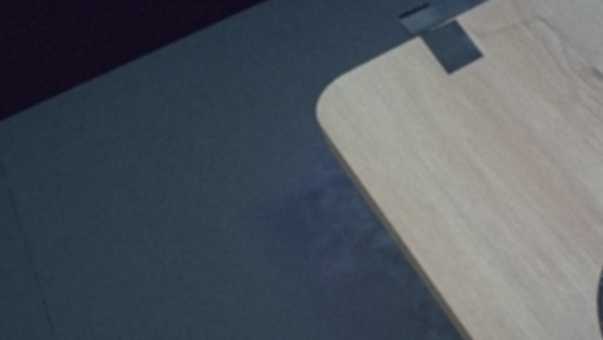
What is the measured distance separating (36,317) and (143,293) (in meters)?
0.129

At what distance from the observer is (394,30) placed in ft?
6.036

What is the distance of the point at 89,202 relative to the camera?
1775 mm

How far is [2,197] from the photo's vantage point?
6.005 ft

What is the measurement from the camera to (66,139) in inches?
73.85

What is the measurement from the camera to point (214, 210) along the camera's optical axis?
5.581ft

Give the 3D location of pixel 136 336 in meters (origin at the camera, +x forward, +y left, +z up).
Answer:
(1.595, 0.179, -0.180)

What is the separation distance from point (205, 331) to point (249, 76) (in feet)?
1.350

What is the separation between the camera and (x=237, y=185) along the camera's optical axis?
67.70 inches

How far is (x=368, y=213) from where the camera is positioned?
1.624 metres

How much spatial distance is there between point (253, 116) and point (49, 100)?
0.307 metres

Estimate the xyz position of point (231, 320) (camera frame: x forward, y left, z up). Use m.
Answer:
(1.570, 0.075, -0.161)

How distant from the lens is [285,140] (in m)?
1.751

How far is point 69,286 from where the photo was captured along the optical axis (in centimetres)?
168.1

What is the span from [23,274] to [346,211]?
0.390 metres

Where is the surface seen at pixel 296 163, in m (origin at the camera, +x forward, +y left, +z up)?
(1.717, 0.006, 0.007)
